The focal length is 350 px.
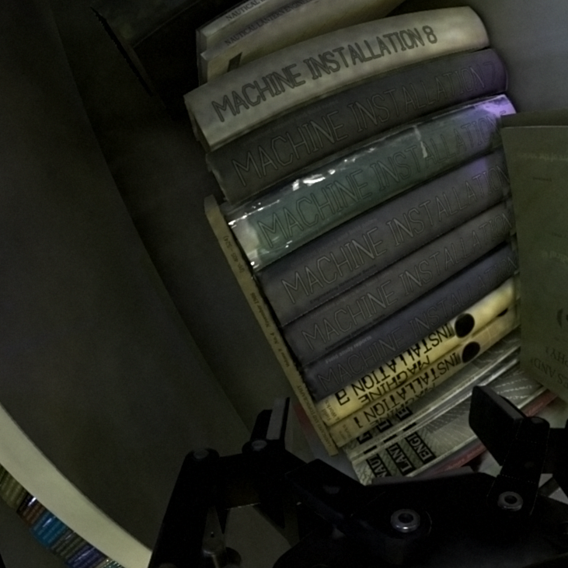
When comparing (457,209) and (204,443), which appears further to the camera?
(204,443)

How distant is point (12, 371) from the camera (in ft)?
0.32

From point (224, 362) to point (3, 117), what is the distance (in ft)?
1.18

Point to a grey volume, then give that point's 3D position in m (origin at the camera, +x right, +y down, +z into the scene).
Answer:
(282, 141), at (-0.002, -0.089, 0.204)

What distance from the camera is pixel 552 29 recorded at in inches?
5.90

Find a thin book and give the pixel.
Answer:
[302, 395]

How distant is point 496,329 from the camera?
287 mm

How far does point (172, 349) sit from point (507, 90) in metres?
0.39

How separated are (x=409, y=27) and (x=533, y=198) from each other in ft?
0.53

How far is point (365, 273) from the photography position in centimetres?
24.2

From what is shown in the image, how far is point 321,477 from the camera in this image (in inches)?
3.06

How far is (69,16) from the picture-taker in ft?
0.88

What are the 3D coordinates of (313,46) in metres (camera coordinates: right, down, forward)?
(0.017, -0.161, 0.195)

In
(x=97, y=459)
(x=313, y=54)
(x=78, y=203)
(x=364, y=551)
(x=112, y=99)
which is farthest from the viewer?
(x=112, y=99)

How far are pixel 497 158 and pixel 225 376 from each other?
0.39 m

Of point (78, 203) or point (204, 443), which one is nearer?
point (78, 203)

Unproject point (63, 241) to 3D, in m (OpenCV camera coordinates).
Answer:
(-0.135, -0.029, 0.182)

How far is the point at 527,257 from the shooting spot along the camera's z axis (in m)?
0.24

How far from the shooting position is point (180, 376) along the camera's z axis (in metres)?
0.30
